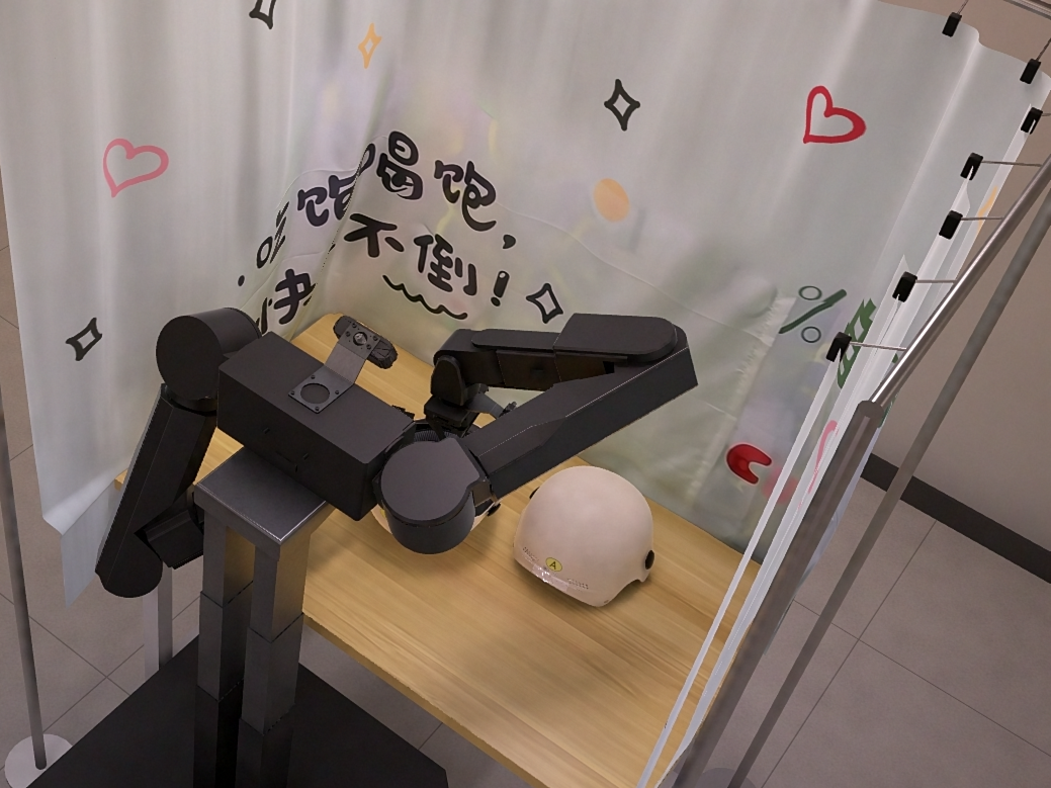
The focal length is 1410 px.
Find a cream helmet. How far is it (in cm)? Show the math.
Position in the image: (576, 553)
Edge pixels: (529, 502), (652, 564)
Apparent size = √((652 - 529)² + (564 - 502)²) = 138 px
Actual size ≈ 22.6 cm
Distance = focal length × actual size / apparent size = 1410 × 22.6 / 138 = 230.9 cm
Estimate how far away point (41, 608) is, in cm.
305.9
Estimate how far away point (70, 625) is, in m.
3.036
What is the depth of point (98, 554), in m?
2.174
